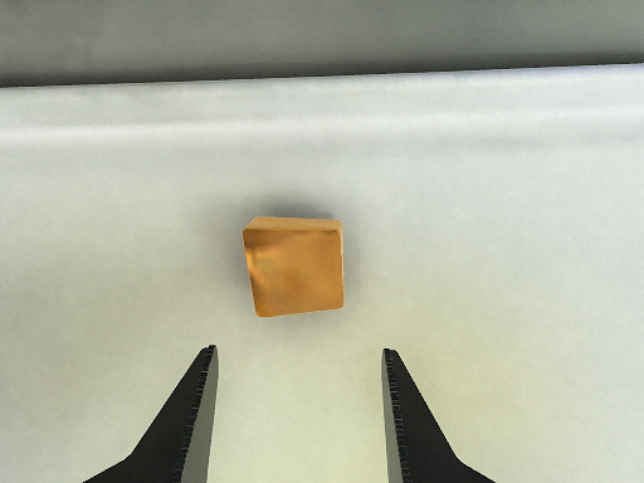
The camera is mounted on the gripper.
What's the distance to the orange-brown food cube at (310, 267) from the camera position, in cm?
Roughly 14.1 cm
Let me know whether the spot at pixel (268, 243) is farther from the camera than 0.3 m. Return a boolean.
False
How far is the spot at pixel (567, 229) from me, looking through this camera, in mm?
Roughly 156 mm
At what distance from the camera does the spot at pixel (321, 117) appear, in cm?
Roughly 15.1 cm
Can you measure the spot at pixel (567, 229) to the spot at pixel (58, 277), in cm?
Roughly 11.3 cm
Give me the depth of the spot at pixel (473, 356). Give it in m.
Roughly 0.162 m
